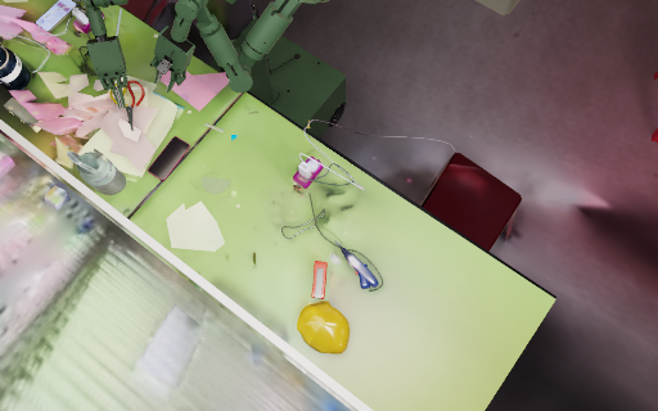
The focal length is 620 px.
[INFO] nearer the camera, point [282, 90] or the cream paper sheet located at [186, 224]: cream paper sheet located at [186, 224]
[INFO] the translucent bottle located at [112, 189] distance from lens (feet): 6.6
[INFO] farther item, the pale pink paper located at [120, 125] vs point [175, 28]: pale pink paper located at [120, 125]
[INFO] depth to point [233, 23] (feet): 7.0
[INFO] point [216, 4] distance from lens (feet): 6.7
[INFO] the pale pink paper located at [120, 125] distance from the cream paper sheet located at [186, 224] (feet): 1.4
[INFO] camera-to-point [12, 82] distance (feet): 7.0
